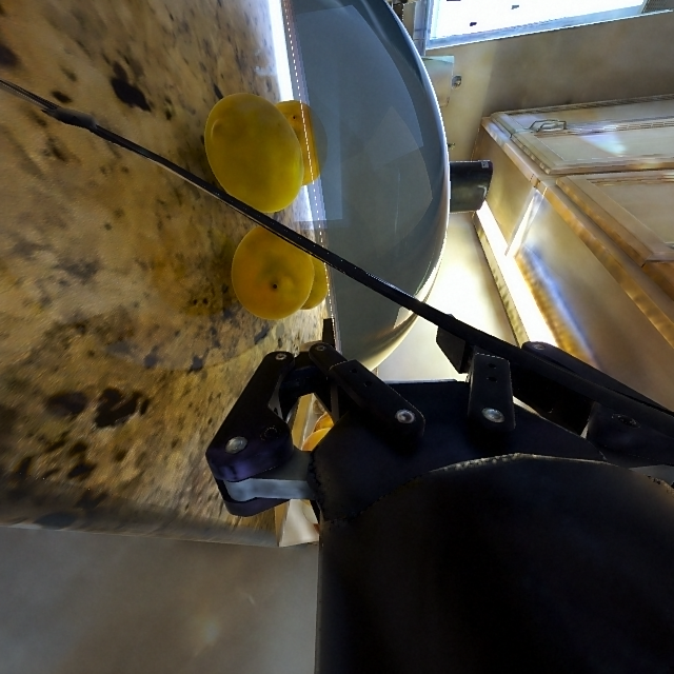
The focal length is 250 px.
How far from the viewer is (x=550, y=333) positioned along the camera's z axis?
0.592m

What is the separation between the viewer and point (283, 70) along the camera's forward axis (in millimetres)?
255

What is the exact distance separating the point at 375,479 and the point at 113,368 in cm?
12.2

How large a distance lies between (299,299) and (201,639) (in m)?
0.590

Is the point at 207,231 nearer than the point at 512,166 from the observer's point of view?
Yes

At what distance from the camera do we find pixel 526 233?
724 millimetres

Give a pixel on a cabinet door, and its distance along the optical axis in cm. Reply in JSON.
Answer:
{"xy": [657, 145], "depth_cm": 66.3}

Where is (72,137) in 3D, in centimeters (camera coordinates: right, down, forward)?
(-9.8, -7.4, 9.3)

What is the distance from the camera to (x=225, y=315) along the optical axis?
18.7cm

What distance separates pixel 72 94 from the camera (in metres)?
0.092

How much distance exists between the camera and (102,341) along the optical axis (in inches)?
4.20

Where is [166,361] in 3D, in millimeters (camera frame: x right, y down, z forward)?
(-94, 14, 139)

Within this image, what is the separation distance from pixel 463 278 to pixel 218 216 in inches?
35.74

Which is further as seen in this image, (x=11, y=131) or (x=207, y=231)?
(x=207, y=231)

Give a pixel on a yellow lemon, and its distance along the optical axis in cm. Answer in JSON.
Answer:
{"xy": [263, 164], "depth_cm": 14.3}

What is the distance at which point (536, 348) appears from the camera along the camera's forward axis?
11.2 centimetres

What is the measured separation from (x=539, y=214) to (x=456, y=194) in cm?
28.6

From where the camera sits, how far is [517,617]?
26mm

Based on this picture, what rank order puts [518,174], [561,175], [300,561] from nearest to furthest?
[300,561]
[561,175]
[518,174]
